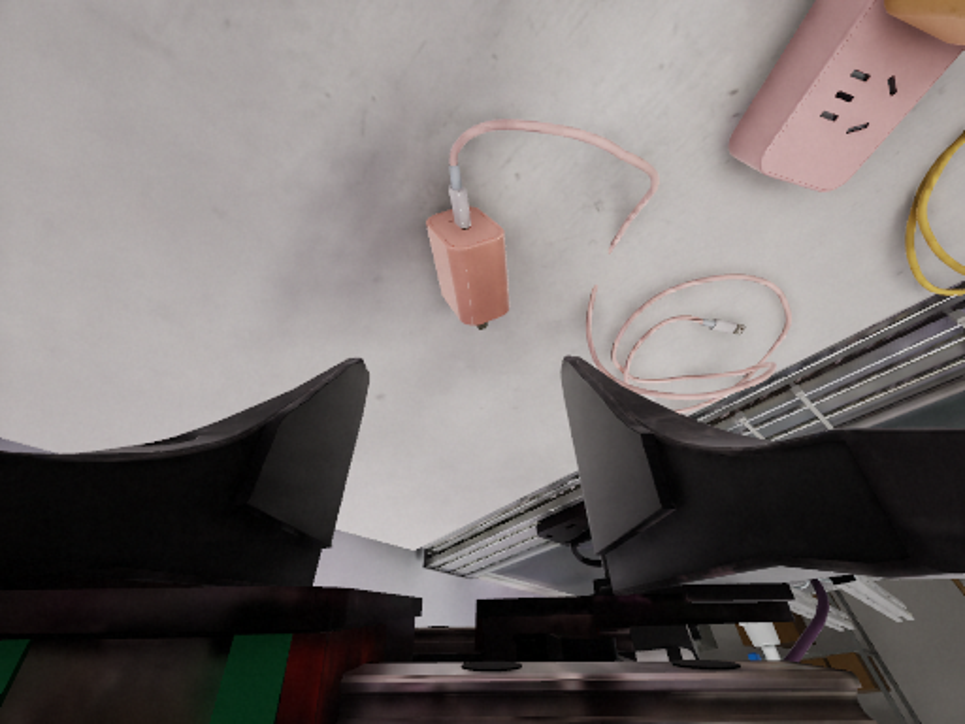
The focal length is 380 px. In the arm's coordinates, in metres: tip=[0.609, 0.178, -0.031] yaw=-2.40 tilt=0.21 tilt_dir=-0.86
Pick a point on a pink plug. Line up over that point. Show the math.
Pink plug: pixel (477, 300)
Going straight down, the gripper lands at: (463, 296)
Offset right in the image ~ 0.006 m
Offset up in the image ~ -0.003 m
Image right, in the arm's axes = (cos(yaw), sin(yaw)) = (cos(-2.40), sin(-2.40)) = (-0.737, -0.675)
Image up, in the arm's axes = (-sin(yaw), cos(yaw)) = (0.675, -0.737)
Move = offset right * image right + offset up * image up = 0.006 * (-0.737, -0.675) + (-0.003) * (0.675, -0.737) = (-0.006, -0.002) m
Goal = tip + move = (0.609, 0.178) + (-0.006, -0.002) = (0.603, 0.176) m
Length of the move = sqrt((-0.006)**2 + (-0.002)**2) = 0.006 m
Lined up to begin with (within 0.02 m)? 0.006 < 0.02, so yes
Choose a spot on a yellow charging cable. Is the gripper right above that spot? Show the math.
Yellow charging cable: pixel (920, 198)
Going straight down, the gripper lands at: (463, 296)
Offset right in the image ~ 0.227 m
Offset up in the image ~ 0.024 m
Image right, in the arm's axes = (cos(yaw), sin(yaw)) = (cos(-2.40), sin(-2.40)) = (-0.737, -0.675)
Image up, in the arm's axes = (-sin(yaw), cos(yaw)) = (0.675, -0.737)
Move = offset right * image right + offset up * image up = 0.227 * (-0.737, -0.675) + 0.024 * (0.675, -0.737) = (-0.151, -0.171) m
Goal = tip + move = (0.609, 0.178) + (-0.151, -0.171) = (0.458, 0.007) m
Length of the move = sqrt((-0.151)**2 + (-0.171)**2) = 0.228 m
Lined up (within 0.02 m)? 0.228 >= 0.02, so no
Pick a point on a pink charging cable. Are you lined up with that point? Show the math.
Pink charging cable: pixel (730, 329)
Going straight down, the gripper lands at: (463, 296)
Offset right in the image ~ 0.168 m
Offset up in the image ~ -0.056 m
Image right, in the arm's axes = (cos(yaw), sin(yaw)) = (cos(-2.40), sin(-2.40)) = (-0.737, -0.675)
Image up, in the arm's axes = (-sin(yaw), cos(yaw)) = (0.675, -0.737)
Move = offset right * image right + offset up * image up = 0.168 * (-0.737, -0.675) + (-0.056) * (0.675, -0.737) = (-0.162, -0.072) m
Goal = tip + move = (0.609, 0.178) + (-0.162, -0.072) = (0.447, 0.106) m
Length of the move = sqrt((-0.162)**2 + (-0.072)**2) = 0.177 m
Lined up (within 0.02 m)? 0.177 >= 0.02, so no
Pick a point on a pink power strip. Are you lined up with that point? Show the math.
Pink power strip: pixel (815, 95)
Going straight down, the gripper lands at: (463, 296)
Offset right in the image ~ 0.133 m
Offset up in the image ~ 0.072 m
Image right, in the arm's axes = (cos(yaw), sin(yaw)) = (cos(-2.40), sin(-2.40)) = (-0.737, -0.675)
Image up, in the arm's axes = (-sin(yaw), cos(yaw)) = (0.675, -0.737)
Move = offset right * image right + offset up * image up = 0.133 * (-0.737, -0.675) + 0.072 * (0.675, -0.737) = (-0.049, -0.143) m
Goal = tip + move = (0.609, 0.178) + (-0.049, -0.143) = (0.560, 0.035) m
Length of the move = sqrt((-0.049)**2 + (-0.143)**2) = 0.151 m
Lined up (within 0.02 m)? 0.151 >= 0.02, so no
